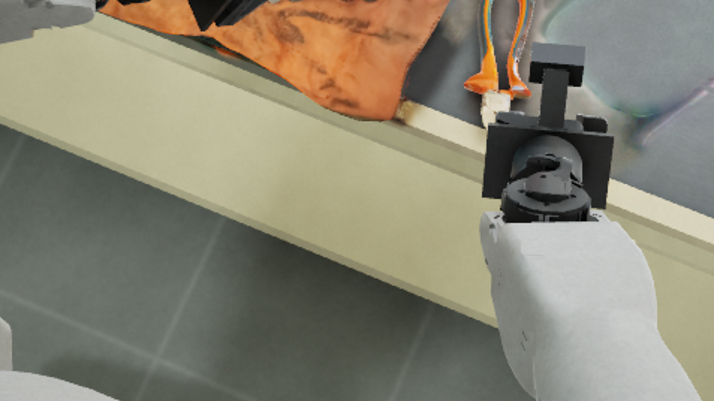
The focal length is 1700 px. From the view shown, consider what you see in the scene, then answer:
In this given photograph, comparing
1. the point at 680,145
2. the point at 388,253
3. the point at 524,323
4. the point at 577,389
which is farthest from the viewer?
the point at 388,253

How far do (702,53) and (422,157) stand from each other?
58.0 cm

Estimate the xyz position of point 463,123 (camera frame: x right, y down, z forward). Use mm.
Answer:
(99, -72, 1588)

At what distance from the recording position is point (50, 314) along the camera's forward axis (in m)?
2.66

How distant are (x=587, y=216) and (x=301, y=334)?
1.41 metres

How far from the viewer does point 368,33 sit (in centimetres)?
161.2

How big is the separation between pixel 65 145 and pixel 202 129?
22.7 centimetres

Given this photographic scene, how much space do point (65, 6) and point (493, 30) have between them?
0.43 metres

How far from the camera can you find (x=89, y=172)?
2724 mm

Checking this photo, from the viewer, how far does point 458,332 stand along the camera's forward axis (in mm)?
2611

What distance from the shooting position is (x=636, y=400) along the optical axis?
1025mm

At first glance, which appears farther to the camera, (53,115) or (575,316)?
(53,115)

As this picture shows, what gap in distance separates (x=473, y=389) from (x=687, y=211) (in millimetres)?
1079

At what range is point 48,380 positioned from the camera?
1.05 m

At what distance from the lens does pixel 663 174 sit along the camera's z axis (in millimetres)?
1562

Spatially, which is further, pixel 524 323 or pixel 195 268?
pixel 195 268

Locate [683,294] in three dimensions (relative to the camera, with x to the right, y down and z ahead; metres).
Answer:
(0.488, 0.140, 2.545)

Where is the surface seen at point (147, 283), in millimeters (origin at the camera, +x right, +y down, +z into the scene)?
(-329, 130, 2666)

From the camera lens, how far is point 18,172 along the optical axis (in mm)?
2732

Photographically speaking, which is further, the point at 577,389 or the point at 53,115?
the point at 53,115

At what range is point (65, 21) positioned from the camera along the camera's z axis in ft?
4.64

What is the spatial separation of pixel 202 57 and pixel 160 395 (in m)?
0.67

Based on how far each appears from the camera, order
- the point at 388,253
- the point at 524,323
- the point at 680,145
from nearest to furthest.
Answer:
1. the point at 524,323
2. the point at 680,145
3. the point at 388,253
